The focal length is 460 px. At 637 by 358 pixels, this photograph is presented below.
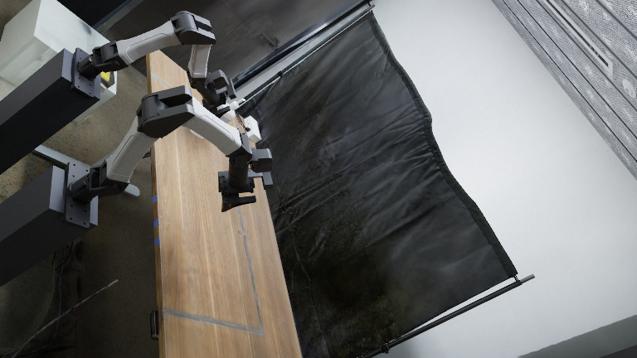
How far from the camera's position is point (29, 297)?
191.5cm

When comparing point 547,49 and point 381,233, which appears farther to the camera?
point 547,49

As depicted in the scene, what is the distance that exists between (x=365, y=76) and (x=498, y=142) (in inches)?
34.87

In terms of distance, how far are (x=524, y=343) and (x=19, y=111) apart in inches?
88.99

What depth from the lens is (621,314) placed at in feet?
6.474

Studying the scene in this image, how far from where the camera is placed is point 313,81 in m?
2.436

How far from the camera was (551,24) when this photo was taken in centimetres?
209.8

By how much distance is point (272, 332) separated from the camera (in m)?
1.746

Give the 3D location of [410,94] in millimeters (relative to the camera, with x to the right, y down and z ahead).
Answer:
(432, -397, 2146)

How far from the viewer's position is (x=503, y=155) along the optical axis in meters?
2.529

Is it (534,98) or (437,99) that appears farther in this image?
(437,99)

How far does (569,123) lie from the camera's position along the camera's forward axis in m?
2.417

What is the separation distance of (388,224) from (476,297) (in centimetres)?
73.9

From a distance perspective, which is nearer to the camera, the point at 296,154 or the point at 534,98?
the point at 296,154

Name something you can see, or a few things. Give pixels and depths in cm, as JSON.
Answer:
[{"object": "white power outlet box", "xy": [251, 131], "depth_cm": 244.8}]

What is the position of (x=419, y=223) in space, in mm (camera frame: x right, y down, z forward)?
(413, 182, 1868)

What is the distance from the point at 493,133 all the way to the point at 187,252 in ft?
6.136

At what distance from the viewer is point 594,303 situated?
2.039 metres
